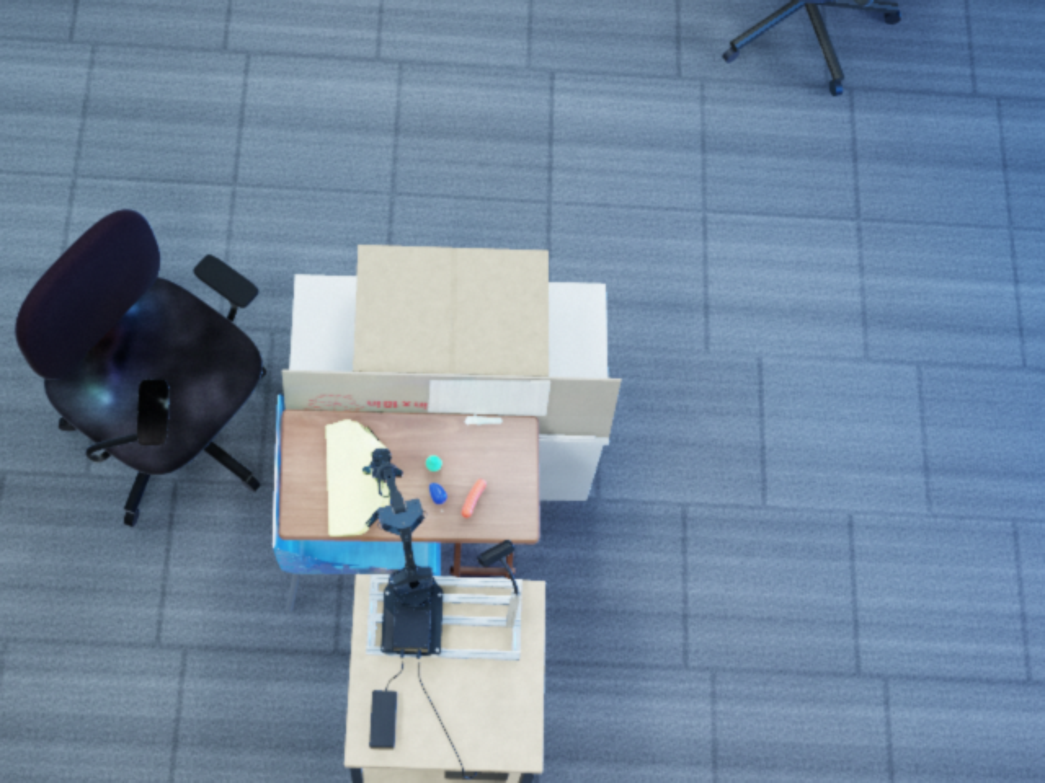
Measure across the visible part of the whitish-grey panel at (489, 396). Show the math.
True span ≈ 30.6 cm
Edges: (429, 394), (548, 398)
Span in the image = √((548 - 429)² + (398 - 394)²) = 119 px
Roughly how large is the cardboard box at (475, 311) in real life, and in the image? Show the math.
True span ≈ 49.6 cm
Edges: (356, 308), (548, 313)
Span in the image = √((548 - 356)² + (313 - 308)²) = 192 px
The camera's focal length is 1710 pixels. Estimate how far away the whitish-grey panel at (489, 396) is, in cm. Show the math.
Distance from the camera = focal length × true span / span in the image = 1710 × 30.6 / 119 = 439.7 cm
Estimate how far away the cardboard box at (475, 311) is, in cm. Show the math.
Distance from the camera = focal length × true span / span in the image = 1710 × 49.6 / 192 = 441.8 cm
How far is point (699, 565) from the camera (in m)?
5.02
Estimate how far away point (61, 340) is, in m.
4.53
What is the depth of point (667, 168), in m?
5.54
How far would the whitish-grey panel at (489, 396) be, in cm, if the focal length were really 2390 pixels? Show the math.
Distance from the camera = focal length × true span / span in the image = 2390 × 30.6 / 119 = 614.6 cm
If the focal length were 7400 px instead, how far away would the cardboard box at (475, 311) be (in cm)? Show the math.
Distance from the camera = focal length × true span / span in the image = 7400 × 49.6 / 192 = 1911.7 cm
